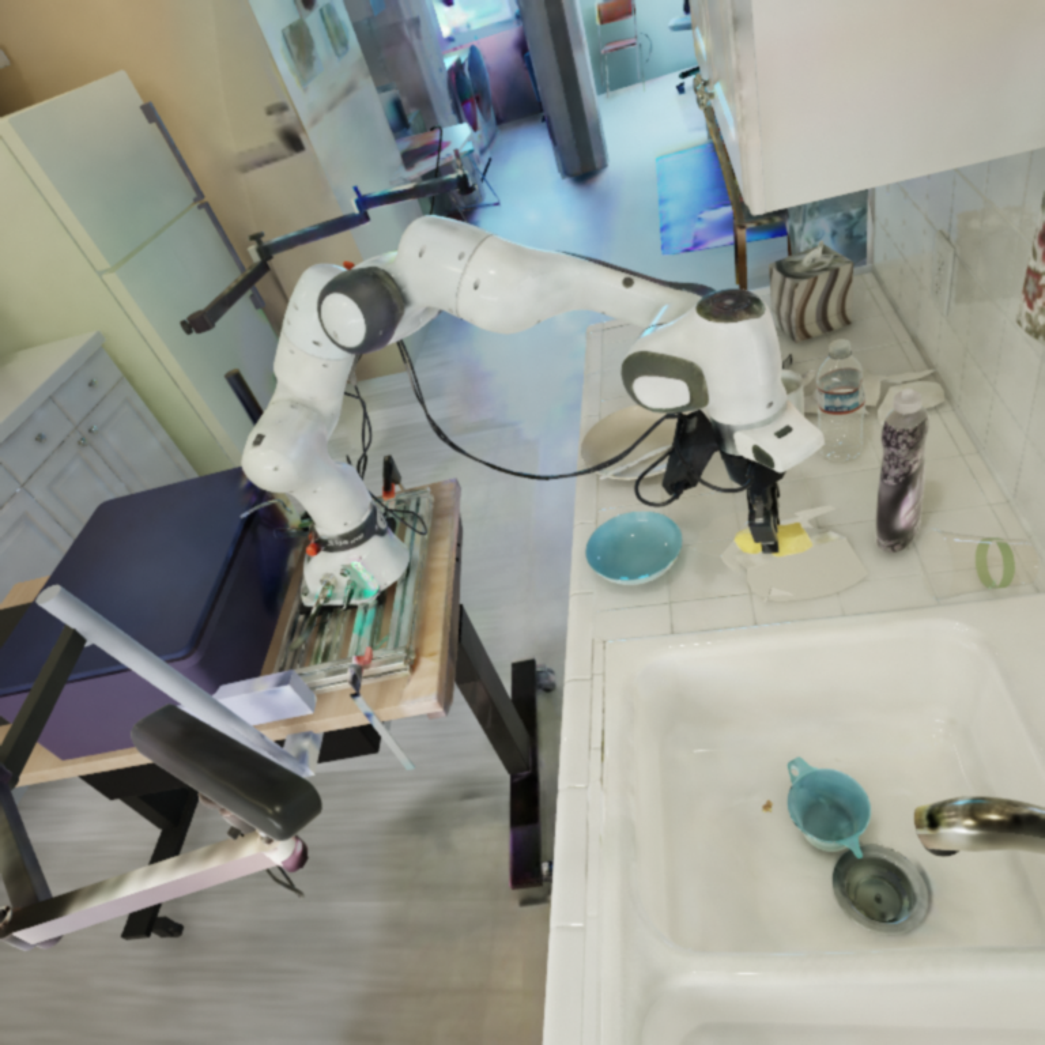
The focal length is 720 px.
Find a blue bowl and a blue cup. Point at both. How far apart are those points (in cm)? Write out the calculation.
Blue bowl: at (622, 536), depth: about 114.1 cm
Blue cup: at (818, 798), depth: about 96.7 cm
Difference across the image: about 41.9 cm
Depth difference = 114.1 - 96.7 = 17.4 cm
Straight-line distance = sqrt(difference across the image^2 + depth difference^2) = sqrt(41.9^2 + 17.4^2) = 45.4 cm
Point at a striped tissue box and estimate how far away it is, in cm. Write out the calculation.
Location: (795, 304)
Opposite edges: (771, 307), (852, 278)
Apparent span = sqrt((852 - 771)^2 + (307 - 278)^2) = 86 px
True span: about 15.9 cm
Distance from the camera = focal length * true span / apparent span = 720 * 15.9 / 86 = 133.1 cm
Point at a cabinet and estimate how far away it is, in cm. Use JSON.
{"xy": [747, 162], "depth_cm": 74.3}
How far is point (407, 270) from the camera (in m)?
0.891
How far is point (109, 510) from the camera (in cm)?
154.2
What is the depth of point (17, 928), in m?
0.583
